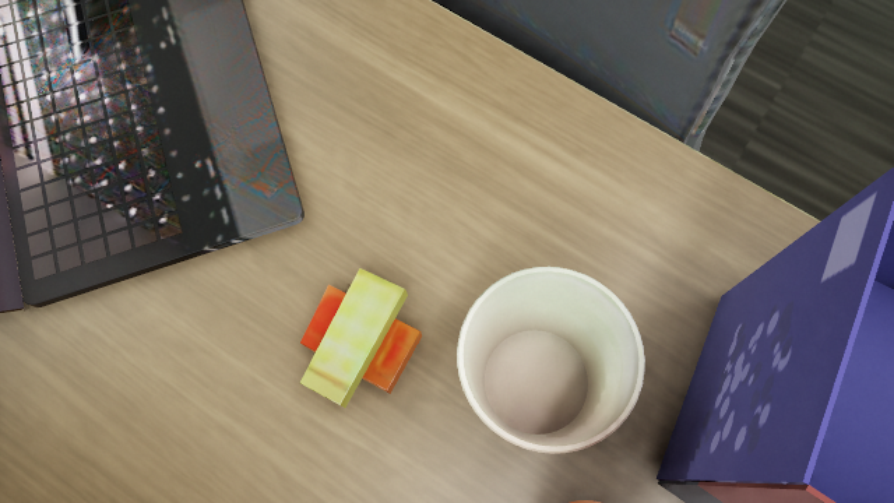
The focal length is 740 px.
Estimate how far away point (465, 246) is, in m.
0.51
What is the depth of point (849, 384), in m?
0.35
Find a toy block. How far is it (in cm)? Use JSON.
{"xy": [368, 323], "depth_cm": 46.1}
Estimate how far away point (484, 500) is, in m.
0.46
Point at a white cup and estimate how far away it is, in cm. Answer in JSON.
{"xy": [541, 330], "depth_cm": 48.3}
